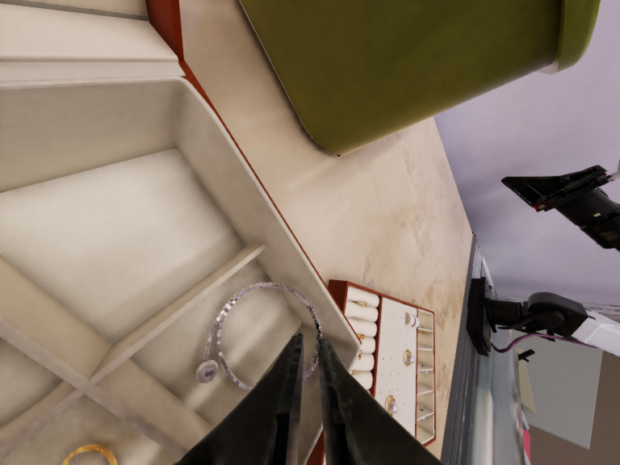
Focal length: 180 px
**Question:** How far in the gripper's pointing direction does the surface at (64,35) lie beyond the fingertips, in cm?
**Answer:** about 1.5 centimeters

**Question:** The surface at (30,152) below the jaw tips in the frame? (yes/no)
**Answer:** no

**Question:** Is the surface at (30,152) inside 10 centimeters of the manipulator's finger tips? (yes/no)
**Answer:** no

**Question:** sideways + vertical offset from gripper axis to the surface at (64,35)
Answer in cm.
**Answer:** left 7.2 centimeters and up 12.1 centimeters

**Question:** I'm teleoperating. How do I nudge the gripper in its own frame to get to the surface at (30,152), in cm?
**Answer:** left 10.1 centimeters, up 8.9 centimeters and forward 1.1 centimeters

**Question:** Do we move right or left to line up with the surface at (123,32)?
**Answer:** left

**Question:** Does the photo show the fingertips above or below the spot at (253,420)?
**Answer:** above

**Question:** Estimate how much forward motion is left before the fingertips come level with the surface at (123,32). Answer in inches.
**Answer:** about 1.1 inches

